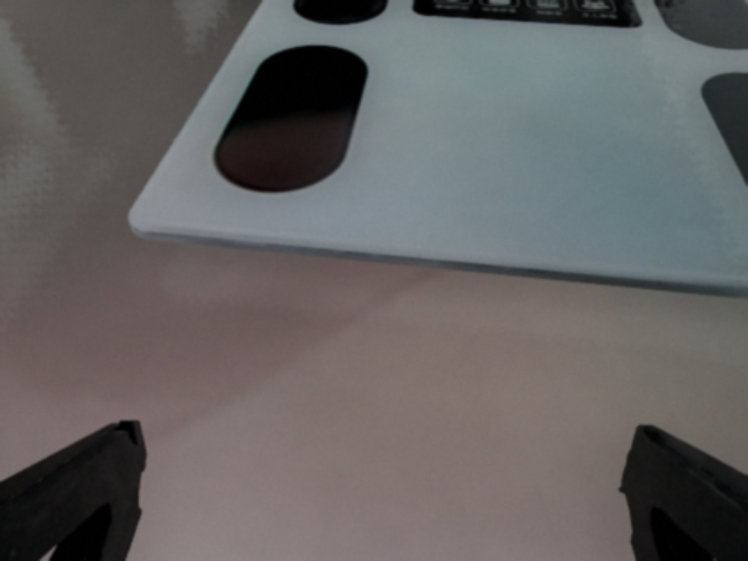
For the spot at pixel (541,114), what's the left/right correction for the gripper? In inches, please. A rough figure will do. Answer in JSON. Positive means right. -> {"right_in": 2}
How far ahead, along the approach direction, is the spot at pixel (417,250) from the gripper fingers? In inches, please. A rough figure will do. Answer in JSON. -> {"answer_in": 3}
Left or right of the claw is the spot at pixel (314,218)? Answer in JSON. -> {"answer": "left"}
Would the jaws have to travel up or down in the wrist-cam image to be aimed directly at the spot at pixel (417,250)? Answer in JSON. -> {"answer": "up"}
